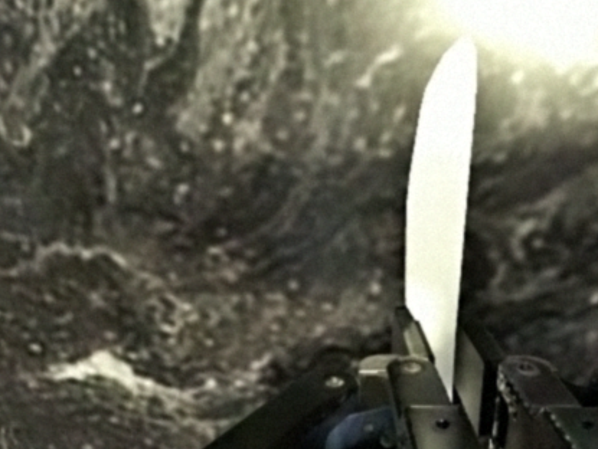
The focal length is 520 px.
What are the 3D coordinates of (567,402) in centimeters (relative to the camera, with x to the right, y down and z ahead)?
(5.5, 3.7, 10.2)

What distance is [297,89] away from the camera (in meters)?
0.163

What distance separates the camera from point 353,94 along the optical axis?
0.522ft

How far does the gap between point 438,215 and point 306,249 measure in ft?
0.163

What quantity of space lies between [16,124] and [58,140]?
0.017 m

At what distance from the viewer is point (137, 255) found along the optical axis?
0.193m

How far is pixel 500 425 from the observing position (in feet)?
0.389

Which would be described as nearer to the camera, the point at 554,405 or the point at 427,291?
the point at 554,405

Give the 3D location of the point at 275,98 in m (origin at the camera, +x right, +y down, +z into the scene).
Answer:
(-0.007, -0.038, 0.166)

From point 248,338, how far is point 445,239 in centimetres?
8.4

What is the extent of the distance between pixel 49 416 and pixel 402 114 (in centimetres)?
19.7

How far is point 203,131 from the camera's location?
17.5 centimetres

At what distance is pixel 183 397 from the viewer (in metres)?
0.203

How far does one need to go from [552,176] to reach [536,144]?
0.010m

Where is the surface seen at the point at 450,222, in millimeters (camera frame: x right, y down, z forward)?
(41, 0, 142)

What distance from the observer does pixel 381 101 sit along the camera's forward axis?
157 mm

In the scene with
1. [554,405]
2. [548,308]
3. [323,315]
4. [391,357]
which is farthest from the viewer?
[323,315]

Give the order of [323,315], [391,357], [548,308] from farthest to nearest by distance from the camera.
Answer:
1. [323,315]
2. [548,308]
3. [391,357]

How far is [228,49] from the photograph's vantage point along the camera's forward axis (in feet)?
0.546

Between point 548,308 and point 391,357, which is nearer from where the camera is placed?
point 391,357

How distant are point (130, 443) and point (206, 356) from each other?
0.206ft

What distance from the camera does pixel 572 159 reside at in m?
0.147

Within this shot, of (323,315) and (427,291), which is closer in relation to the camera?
(427,291)
